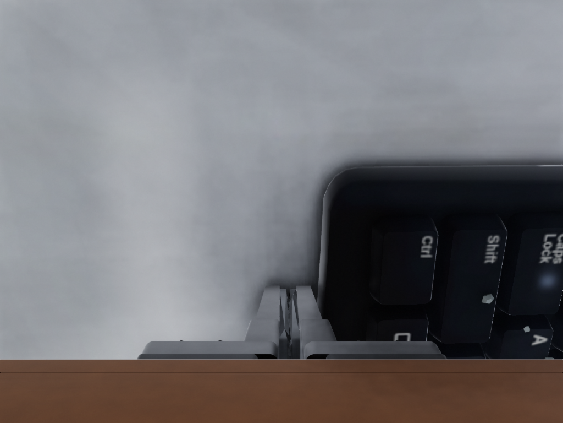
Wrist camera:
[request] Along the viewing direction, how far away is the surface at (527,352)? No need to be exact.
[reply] Somewhere near 19 centimetres.
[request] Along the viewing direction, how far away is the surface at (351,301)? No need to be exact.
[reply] Roughly 18 centimetres from the viewpoint.
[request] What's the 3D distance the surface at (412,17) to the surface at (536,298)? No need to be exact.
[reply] The distance is about 9 centimetres.
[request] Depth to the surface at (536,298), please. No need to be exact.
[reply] Looks like 18 centimetres.
